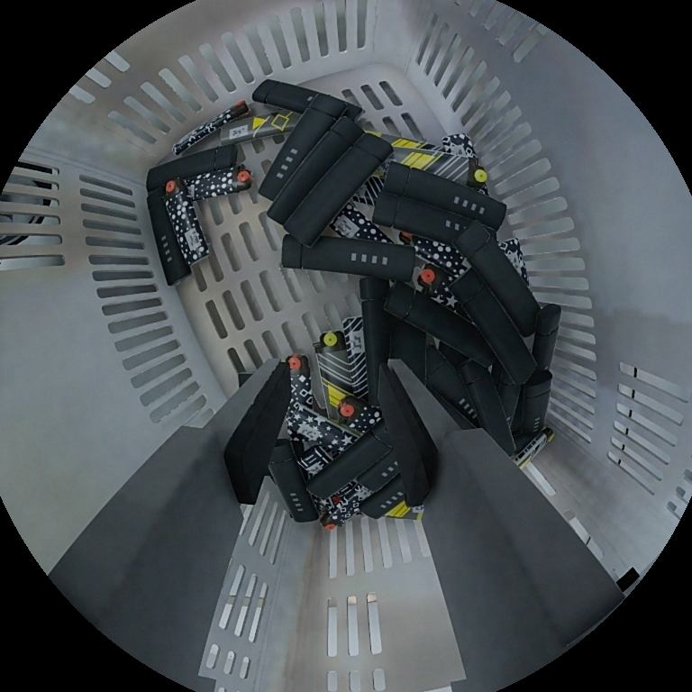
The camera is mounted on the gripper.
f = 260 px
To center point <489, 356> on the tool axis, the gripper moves 0.096 m to the right and 0.014 m down.
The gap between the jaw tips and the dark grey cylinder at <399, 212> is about 0.109 m.
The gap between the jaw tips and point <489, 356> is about 0.115 m.
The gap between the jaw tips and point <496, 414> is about 0.131 m.
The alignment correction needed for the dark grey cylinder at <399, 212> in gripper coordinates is 0.037 m to the right and 0.070 m up.
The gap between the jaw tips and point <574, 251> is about 0.144 m.
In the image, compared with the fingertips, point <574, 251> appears higher.
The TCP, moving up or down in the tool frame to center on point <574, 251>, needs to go 0.056 m up.
